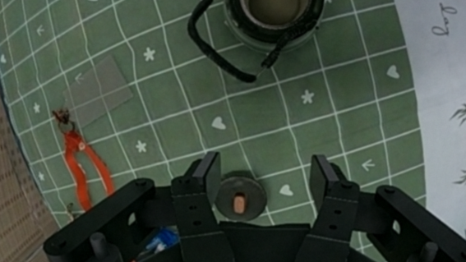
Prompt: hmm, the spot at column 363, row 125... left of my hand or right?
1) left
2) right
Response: 2) right

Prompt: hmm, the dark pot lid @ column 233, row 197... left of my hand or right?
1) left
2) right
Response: 1) left

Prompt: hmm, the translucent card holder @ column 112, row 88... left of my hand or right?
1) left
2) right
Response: 1) left

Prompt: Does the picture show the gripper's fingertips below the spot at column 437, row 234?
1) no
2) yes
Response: 1) no

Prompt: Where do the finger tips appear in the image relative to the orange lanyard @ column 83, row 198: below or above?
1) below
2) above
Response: 2) above

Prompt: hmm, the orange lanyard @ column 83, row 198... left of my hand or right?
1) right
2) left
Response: 2) left

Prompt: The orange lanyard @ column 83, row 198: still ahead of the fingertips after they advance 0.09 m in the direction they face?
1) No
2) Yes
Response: 2) Yes

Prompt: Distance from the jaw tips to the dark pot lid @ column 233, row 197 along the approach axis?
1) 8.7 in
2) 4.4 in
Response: 2) 4.4 in

